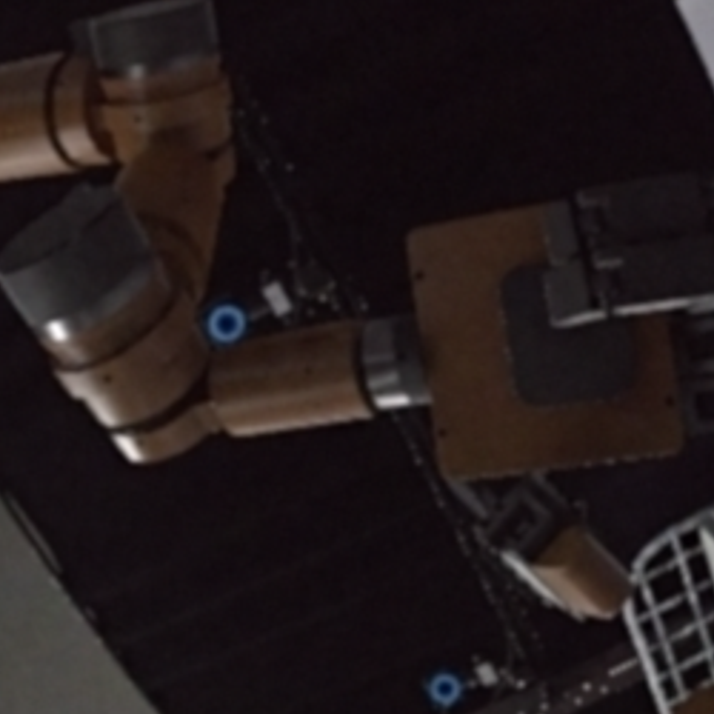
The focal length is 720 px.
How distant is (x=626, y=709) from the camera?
56.14 inches

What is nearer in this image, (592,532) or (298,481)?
(592,532)

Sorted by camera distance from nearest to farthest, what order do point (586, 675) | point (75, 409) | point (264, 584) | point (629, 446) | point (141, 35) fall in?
point (629, 446), point (141, 35), point (586, 675), point (75, 409), point (264, 584)

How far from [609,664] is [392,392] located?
1278mm

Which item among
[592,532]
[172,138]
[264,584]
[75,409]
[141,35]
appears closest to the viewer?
[592,532]

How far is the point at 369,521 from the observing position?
1.500 metres

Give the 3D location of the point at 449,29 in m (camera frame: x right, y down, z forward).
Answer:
(0.178, -0.651, 1.312)

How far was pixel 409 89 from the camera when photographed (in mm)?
1364

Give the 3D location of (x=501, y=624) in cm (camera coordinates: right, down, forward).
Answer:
(34.7, 63.9, 161.0)

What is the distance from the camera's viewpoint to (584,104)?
1.370 m

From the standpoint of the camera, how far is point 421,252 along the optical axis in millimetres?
350

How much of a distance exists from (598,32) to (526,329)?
126.2 centimetres

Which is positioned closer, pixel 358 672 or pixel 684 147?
pixel 684 147

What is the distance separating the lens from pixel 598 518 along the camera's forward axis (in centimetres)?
152.5

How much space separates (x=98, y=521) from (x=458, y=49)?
4.243ft

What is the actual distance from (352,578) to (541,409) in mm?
1293

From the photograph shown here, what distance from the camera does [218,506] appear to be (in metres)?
1.509

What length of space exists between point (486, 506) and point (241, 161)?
46.35 inches

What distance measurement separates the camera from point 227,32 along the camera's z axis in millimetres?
1301

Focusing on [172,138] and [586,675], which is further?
[586,675]

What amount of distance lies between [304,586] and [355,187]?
0.879 m

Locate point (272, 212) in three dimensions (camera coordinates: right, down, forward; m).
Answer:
(-0.168, -0.289, 1.407)

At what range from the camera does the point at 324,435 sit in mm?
1492
